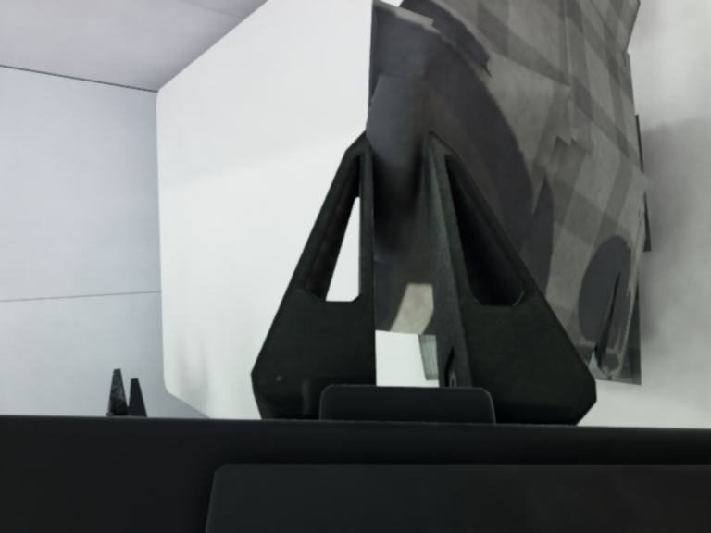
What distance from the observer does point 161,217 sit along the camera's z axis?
1.052 m

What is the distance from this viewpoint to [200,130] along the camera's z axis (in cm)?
87.6

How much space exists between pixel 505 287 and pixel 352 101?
48.8cm

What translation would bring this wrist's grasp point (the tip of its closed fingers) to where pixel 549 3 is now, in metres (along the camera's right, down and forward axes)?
(0.060, -0.071, 0.063)

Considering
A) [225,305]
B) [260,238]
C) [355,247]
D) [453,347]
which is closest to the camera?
[453,347]

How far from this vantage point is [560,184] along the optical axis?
180 millimetres

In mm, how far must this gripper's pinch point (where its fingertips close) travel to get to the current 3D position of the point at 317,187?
486

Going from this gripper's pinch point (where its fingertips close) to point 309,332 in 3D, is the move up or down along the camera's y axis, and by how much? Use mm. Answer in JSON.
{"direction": "down", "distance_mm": 33}

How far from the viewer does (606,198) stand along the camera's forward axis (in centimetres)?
20.3

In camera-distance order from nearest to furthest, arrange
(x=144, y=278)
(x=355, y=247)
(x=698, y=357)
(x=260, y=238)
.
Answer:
(x=698, y=357), (x=355, y=247), (x=260, y=238), (x=144, y=278)

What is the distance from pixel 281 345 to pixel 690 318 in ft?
0.998

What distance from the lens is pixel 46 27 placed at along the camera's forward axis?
755 mm

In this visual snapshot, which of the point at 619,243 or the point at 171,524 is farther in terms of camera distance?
the point at 619,243

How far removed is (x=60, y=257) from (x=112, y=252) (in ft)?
0.291

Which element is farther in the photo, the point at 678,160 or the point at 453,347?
the point at 678,160

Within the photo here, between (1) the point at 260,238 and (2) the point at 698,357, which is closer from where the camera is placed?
(2) the point at 698,357

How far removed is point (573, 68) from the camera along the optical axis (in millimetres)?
188

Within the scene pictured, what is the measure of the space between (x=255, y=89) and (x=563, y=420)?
0.716m

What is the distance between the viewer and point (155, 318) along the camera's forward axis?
106.4cm

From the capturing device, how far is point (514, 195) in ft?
0.542

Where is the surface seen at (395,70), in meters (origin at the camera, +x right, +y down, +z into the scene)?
(0.010, -0.046, 0.124)

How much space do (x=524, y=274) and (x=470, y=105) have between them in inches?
2.90

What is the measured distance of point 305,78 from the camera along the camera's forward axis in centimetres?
61.5

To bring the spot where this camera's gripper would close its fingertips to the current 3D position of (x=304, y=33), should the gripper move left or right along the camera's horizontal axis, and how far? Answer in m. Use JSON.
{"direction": "left", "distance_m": 0.070}

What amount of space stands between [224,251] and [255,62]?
28.1cm

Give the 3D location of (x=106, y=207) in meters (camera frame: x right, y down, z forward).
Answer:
(-0.476, -0.113, 1.006)

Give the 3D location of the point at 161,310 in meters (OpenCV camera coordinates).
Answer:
(-0.395, 0.090, 1.071)
